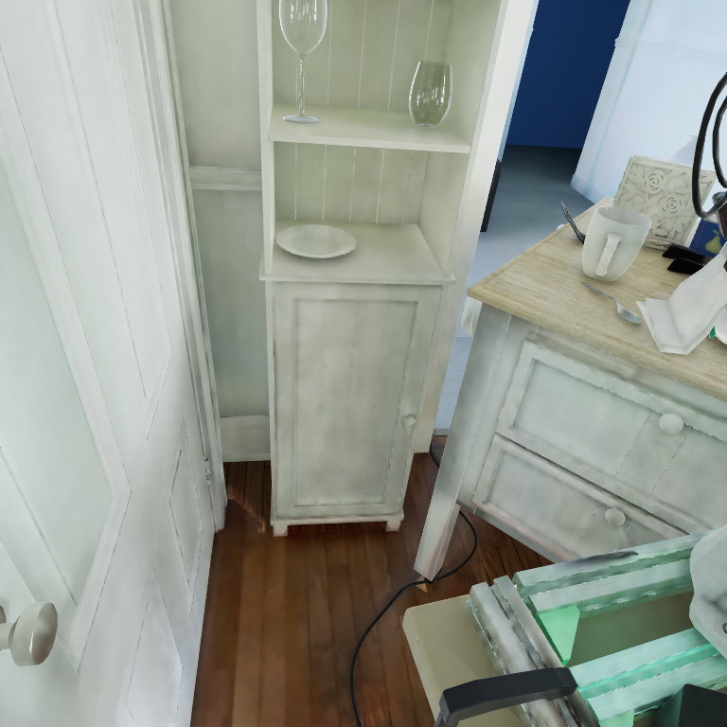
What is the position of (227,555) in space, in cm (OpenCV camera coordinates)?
(-37.9, 53.5, 140.3)

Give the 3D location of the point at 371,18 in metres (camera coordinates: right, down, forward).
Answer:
(0.016, -0.675, 0.984)

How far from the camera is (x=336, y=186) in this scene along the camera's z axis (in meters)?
1.170

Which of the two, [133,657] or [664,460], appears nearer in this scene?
[133,657]

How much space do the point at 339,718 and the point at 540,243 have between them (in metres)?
1.115

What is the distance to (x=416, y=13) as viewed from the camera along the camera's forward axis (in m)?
0.987

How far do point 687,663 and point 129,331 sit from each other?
2.368 ft

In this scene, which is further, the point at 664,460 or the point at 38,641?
the point at 664,460

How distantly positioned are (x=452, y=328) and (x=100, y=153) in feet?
3.481

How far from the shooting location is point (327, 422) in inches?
48.46

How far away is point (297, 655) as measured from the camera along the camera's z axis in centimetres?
120.7

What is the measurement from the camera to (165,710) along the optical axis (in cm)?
87.0

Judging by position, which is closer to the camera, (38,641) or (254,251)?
(38,641)

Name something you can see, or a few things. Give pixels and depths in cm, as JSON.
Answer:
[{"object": "white plate", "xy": [314, 235], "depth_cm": 112.5}, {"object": "drawer", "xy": [581, 424], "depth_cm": 84.5}, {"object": "cabinet door", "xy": [355, 456], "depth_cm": 131.5}, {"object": "white patterned napkin holder", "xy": [654, 220], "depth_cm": 103.2}, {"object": "round glass", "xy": [431, 113], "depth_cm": 93.4}, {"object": "white cup", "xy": [615, 248], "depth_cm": 85.2}]

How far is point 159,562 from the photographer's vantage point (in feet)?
2.730

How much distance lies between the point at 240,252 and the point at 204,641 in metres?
0.958

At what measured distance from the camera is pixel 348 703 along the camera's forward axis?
1134 mm

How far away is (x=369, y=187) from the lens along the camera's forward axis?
1181mm
